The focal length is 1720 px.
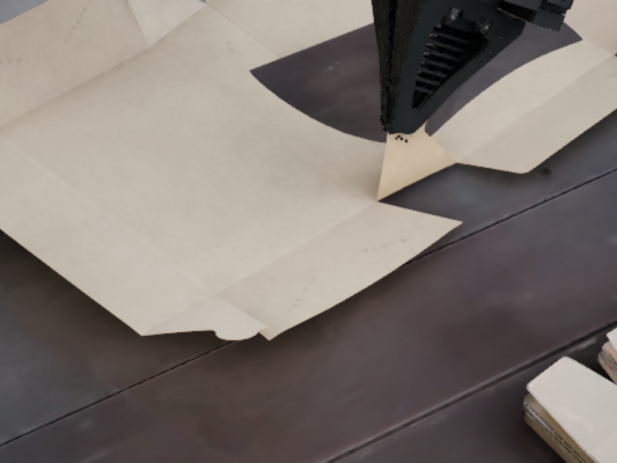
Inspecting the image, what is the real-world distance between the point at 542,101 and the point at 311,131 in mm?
123

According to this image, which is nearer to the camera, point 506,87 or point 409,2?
point 409,2

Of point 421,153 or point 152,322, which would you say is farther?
point 421,153

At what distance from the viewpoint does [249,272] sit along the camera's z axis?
2.671ft

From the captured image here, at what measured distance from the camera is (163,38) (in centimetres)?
96.2

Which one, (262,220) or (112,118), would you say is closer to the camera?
(262,220)

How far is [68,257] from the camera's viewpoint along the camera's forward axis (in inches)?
32.00

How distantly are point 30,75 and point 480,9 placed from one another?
0.257 meters

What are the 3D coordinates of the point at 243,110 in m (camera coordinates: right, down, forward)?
(-0.034, -0.064, 0.913)

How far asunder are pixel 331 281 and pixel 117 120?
0.175 metres

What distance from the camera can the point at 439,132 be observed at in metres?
0.896

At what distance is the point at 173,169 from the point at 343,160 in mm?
87

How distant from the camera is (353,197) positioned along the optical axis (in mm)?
859

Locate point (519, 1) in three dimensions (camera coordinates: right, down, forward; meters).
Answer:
(0.096, -0.105, 0.790)

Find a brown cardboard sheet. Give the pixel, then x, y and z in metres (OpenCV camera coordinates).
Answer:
(254, 203), at (-0.027, -0.014, 0.855)

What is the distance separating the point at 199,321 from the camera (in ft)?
2.533

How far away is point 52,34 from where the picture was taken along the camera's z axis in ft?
3.084

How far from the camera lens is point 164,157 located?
0.883 m
